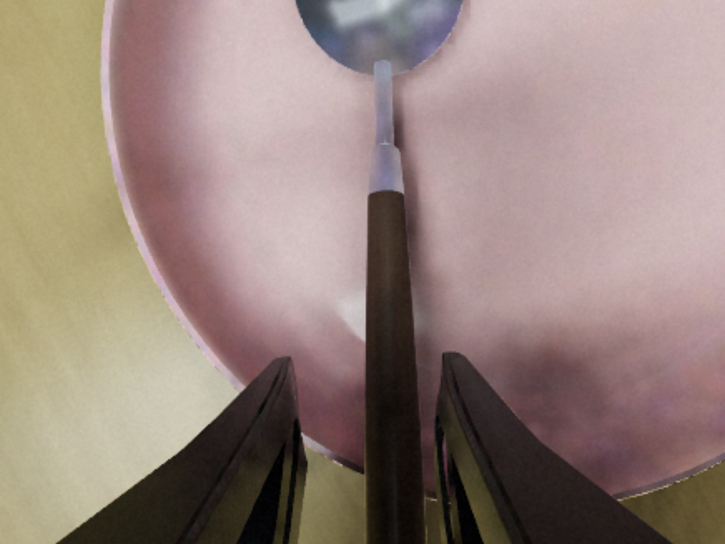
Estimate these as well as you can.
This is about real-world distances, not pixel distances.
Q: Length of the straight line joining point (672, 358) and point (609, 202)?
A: 5.0 cm.
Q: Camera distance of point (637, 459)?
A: 13.0 cm.
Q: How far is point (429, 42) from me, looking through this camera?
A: 14.2 cm.
